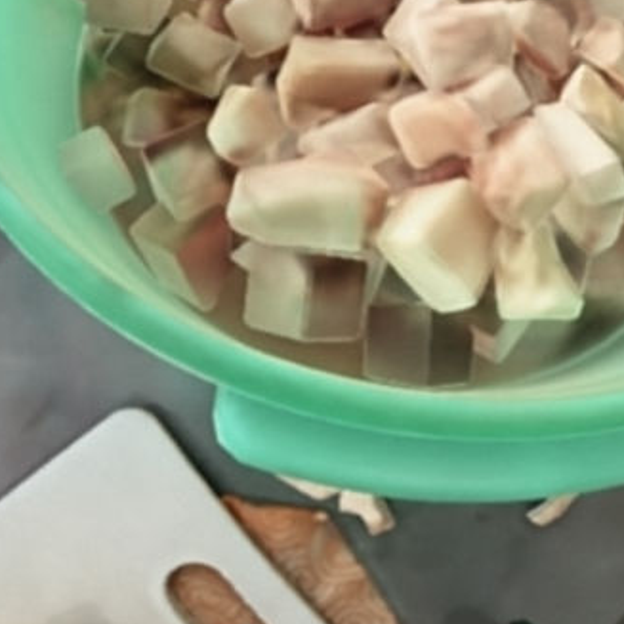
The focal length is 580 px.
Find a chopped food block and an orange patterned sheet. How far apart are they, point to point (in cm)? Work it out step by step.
Chopped food block: at (332, 182), depth ≈ 12.0 cm
Orange patterned sheet: at (352, 607), depth ≈ 19.2 cm
Difference across the image ≈ 15.5 cm
Depth difference = 19.2 - 12.0 = 7.2 cm
Total distance = √(difference across the image² + depth difference²) = √(15.5² + 7.2²) = 17.1 cm
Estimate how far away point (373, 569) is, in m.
0.201
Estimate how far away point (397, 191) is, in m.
0.155
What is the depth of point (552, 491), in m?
0.087
